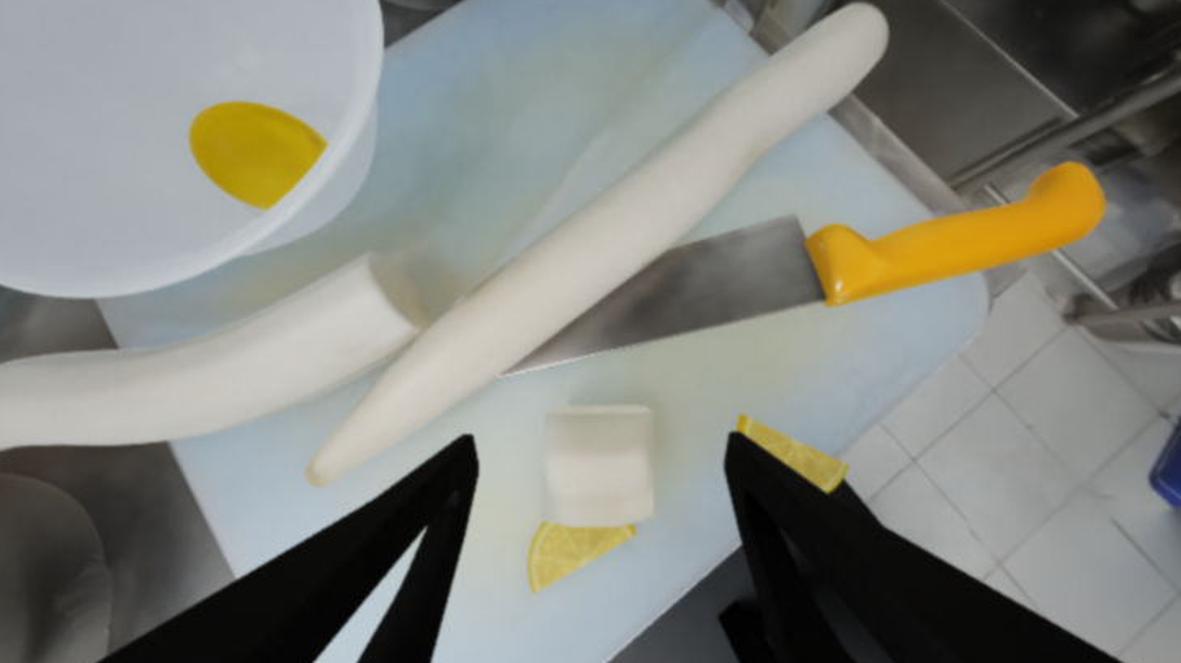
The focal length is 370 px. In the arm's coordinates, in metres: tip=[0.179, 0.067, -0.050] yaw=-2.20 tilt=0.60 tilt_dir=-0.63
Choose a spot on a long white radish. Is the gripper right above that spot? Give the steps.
Long white radish: pixel (211, 384)
Going straight down, the gripper lands at: (601, 429)
Gap right in the image ≈ -0.159 m
Gap up in the image ≈ 0.018 m
Image right, in the arm's axes = (cos(yaw), sin(yaw)) = (cos(-2.20), sin(-2.20)) = (-0.589, -0.808)
Image up, in the arm's axes = (-sin(yaw), cos(yaw)) = (0.808, -0.589)
Move = gap right * image right + gap up * image up = -0.159 * (-0.589, -0.808) + 0.018 * (0.808, -0.589) = (0.108, 0.118) m
Goal = tip + move = (0.179, 0.067) + (0.108, 0.118) = (0.287, 0.185) m
Length of the move = sqrt(0.108^2 + 0.118^2) = 0.160 m
Lined up (within 0.02 m)? 0.160 >= 0.02, so no
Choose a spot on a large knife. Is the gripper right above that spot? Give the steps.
Large knife: pixel (670, 294)
Going straight down, the gripper lands at: (601, 429)
Gap right in the image ≈ 0.037 m
Gap up in the image ≈ 0.061 m
Image right, in the arm's axes = (cos(yaw), sin(yaw)) = (cos(-2.20), sin(-2.20)) = (-0.589, -0.808)
Image up, in the arm's axes = (-sin(yaw), cos(yaw)) = (0.808, -0.589)
Move = gap right * image right + gap up * image up = 0.037 * (-0.589, -0.808) + 0.061 * (0.808, -0.589) = (0.027, -0.066) m
Goal = tip + move = (0.179, 0.067) + (0.027, -0.066) = (0.206, 0.001) m
Length of the move = sqrt(0.027^2 + (-0.066)^2) = 0.071 m
Lined up (within 0.02 m)? 0.071 >= 0.02, so no
